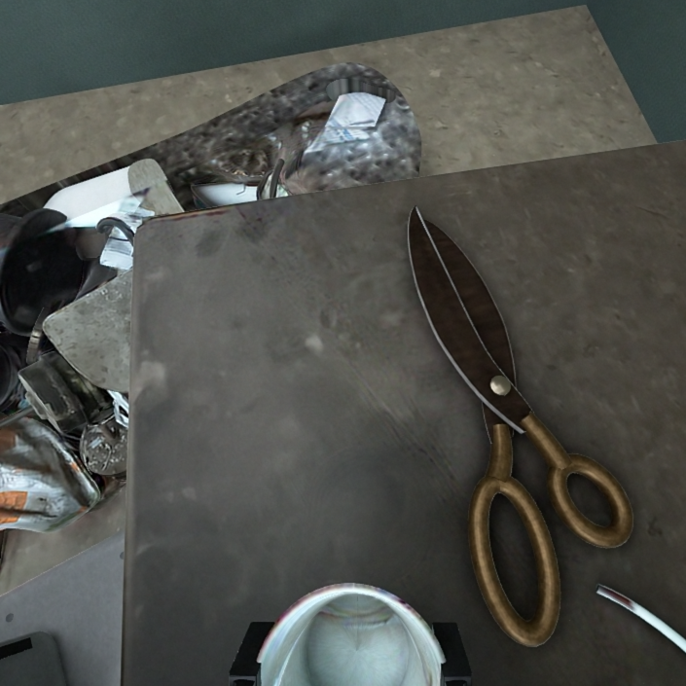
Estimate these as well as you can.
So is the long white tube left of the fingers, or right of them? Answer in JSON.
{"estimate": "right"}
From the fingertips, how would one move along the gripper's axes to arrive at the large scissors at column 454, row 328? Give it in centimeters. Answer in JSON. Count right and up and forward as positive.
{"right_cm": 5.9, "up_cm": 9.2, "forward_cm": 16.6}
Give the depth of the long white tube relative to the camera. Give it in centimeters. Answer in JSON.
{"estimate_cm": 24.5}
